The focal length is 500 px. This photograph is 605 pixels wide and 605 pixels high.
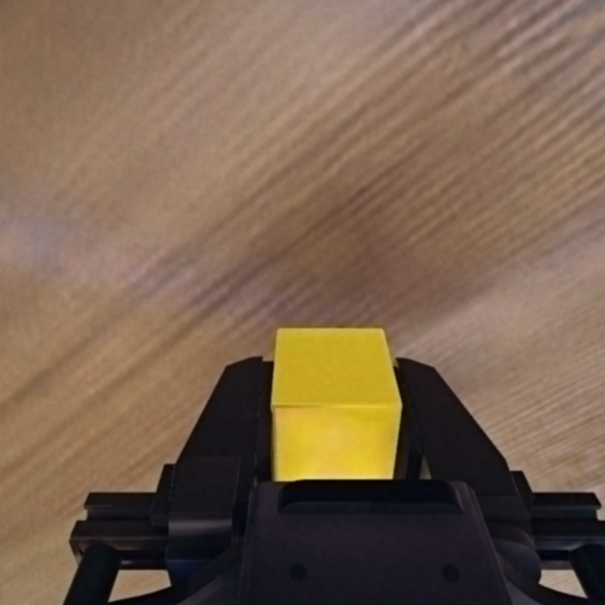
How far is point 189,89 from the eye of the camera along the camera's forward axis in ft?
0.452

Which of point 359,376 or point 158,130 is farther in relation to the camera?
point 158,130

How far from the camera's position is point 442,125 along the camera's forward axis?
0.471ft

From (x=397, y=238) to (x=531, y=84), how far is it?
5.7 cm

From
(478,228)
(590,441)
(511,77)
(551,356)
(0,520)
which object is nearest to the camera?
(511,77)

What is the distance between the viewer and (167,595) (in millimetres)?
71

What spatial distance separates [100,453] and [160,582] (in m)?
0.097

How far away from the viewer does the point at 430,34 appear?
132 mm

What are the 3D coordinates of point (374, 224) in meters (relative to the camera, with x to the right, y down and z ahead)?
(0.023, -0.025, 0.159)

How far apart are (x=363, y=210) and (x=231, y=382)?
7.1 centimetres

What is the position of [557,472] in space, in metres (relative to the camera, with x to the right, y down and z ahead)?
(0.113, 0.075, 0.219)

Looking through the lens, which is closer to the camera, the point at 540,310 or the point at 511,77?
the point at 511,77

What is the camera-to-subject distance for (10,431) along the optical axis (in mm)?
203

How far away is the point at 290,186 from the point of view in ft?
0.499

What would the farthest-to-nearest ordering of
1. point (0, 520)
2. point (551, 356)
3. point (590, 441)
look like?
point (0, 520) > point (590, 441) > point (551, 356)

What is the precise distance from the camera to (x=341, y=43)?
5.21 inches

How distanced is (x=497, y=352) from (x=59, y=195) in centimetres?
16.0

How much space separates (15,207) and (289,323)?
9.5 cm

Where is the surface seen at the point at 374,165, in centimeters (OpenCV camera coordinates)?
(2.2, -4.1, 14.9)

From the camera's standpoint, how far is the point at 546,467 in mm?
218

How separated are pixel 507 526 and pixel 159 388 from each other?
0.144 m

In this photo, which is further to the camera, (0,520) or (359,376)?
(0,520)

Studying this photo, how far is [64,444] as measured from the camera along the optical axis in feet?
0.679
